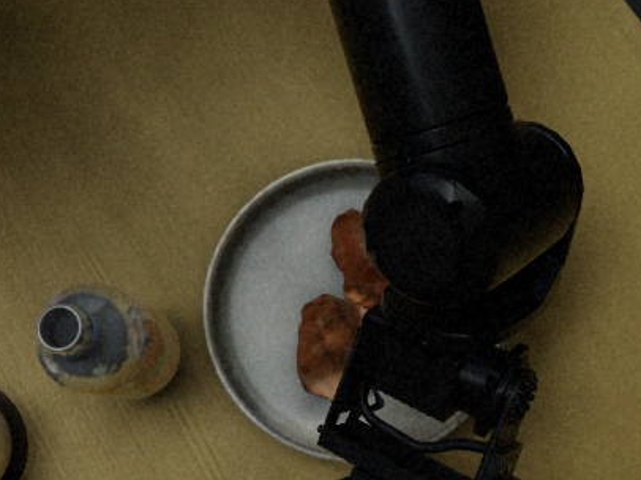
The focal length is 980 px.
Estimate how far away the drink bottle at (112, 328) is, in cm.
56.9
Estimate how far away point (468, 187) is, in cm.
46.5
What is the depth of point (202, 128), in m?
0.74
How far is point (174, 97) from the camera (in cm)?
74.5
